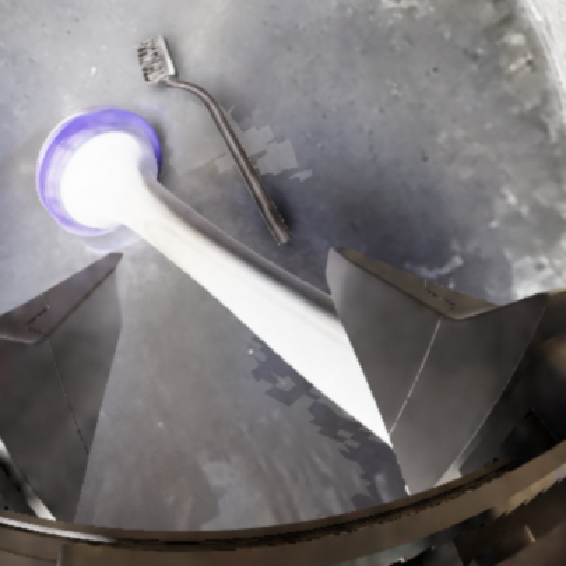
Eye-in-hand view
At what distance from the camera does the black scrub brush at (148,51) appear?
Close to 0.205m.

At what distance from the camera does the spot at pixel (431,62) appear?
Close to 0.179m.

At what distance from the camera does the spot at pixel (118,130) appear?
Close to 0.198m.

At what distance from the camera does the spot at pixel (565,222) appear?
Close to 0.143m.

